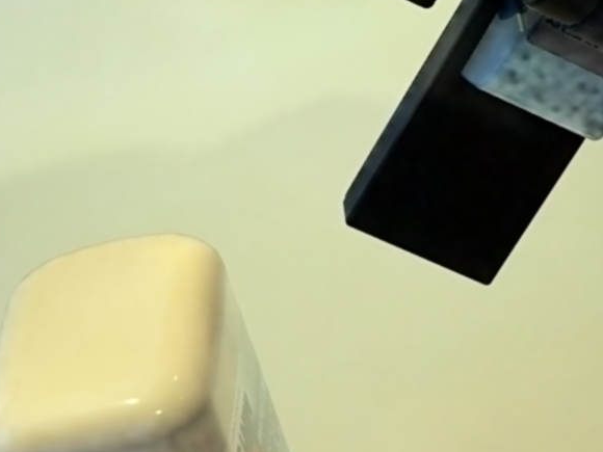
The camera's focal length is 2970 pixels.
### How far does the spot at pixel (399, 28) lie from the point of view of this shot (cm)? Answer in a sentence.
In this image, the depth of the spot at pixel (399, 28) is roughly 75.7 centimeters.

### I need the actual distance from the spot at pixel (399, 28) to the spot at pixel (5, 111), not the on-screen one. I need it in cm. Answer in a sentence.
The spot at pixel (399, 28) and the spot at pixel (5, 111) are 10.7 centimeters apart.

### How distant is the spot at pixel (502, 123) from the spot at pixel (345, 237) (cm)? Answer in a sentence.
distance from the spot at pixel (345, 237) to the spot at pixel (502, 123) is roughly 31.3 centimeters

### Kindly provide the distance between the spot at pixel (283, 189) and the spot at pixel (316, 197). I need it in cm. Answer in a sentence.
Measured in 3D, the distance from the spot at pixel (283, 189) to the spot at pixel (316, 197) is 1.1 centimeters.

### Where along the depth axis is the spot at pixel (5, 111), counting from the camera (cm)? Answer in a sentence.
From the lens, the spot at pixel (5, 111) is about 77.9 centimeters away.

